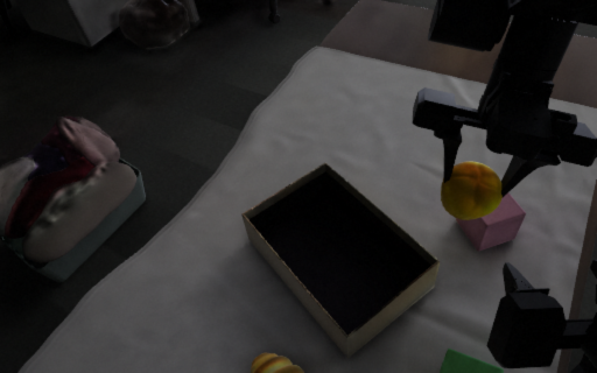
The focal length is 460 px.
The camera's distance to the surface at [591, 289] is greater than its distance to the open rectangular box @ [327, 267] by 0.7 m.
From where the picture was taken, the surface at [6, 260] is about 1.7 m away.
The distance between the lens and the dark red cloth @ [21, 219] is 1.5 m.
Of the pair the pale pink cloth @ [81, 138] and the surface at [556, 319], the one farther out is the pale pink cloth @ [81, 138].
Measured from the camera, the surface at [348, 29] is 1.1 m away.
